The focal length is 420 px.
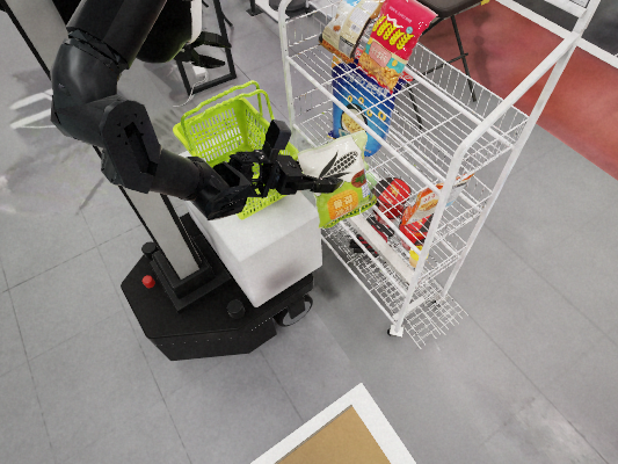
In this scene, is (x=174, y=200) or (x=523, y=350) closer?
(x=523, y=350)

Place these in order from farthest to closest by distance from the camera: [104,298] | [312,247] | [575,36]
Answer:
[104,298] > [312,247] > [575,36]

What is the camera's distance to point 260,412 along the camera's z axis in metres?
1.568

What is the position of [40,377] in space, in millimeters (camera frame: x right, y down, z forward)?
(-1061, 575, 1701)

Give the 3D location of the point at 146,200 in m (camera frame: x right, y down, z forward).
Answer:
(-0.428, -0.085, 1.123)

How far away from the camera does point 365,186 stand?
3.410ft

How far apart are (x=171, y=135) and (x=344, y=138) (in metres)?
1.738

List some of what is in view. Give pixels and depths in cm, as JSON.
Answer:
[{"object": "red snack bag", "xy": [386, 31], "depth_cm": 110.2}, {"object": "white wire rack", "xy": [564, 48], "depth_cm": 76.0}, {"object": "green basket", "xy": [244, 107], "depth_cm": 137.6}]

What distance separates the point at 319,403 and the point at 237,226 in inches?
30.09

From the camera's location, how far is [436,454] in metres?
1.448

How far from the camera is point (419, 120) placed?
91.67 inches

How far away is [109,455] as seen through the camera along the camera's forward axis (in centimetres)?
152.5

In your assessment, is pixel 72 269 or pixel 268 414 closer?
pixel 268 414

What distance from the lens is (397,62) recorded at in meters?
1.104

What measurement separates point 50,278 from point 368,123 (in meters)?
1.605

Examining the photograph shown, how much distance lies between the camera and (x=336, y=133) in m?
1.420

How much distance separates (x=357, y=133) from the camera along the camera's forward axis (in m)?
0.994

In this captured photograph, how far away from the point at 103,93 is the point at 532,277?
1.811m
